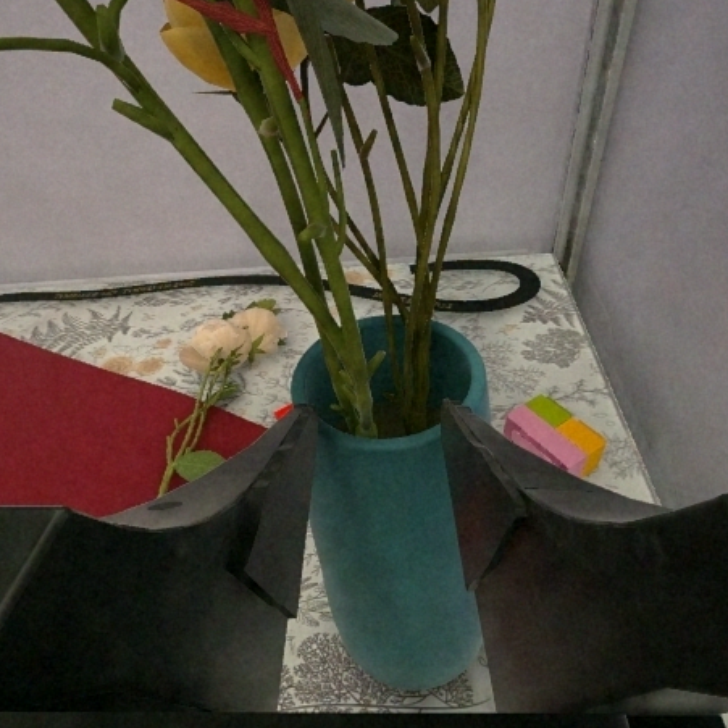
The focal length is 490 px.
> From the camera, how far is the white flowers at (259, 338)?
19.6 in.
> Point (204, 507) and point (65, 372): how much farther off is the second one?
18.6 in.
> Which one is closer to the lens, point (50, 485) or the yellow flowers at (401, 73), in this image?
The yellow flowers at (401, 73).
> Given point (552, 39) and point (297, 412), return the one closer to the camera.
Point (297, 412).
